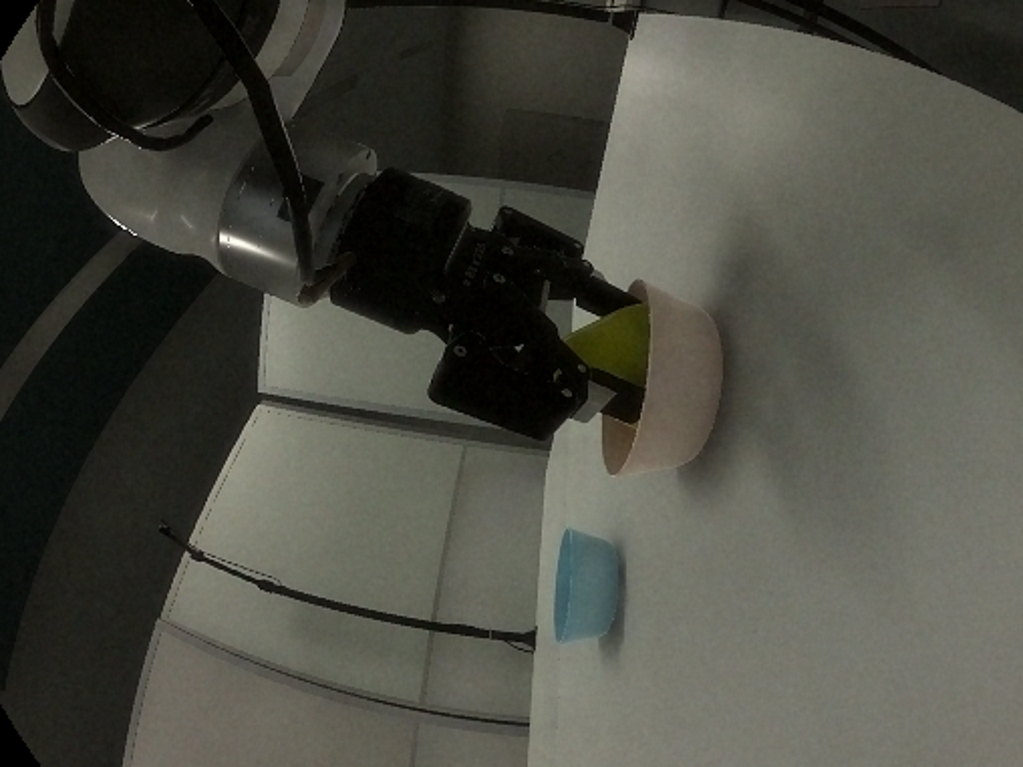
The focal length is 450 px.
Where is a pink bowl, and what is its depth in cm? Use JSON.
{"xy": [675, 391], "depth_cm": 21.4}
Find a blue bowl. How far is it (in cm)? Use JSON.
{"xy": [595, 580], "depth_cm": 36.5}
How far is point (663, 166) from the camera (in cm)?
40.1
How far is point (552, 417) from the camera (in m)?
0.19
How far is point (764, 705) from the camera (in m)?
0.13
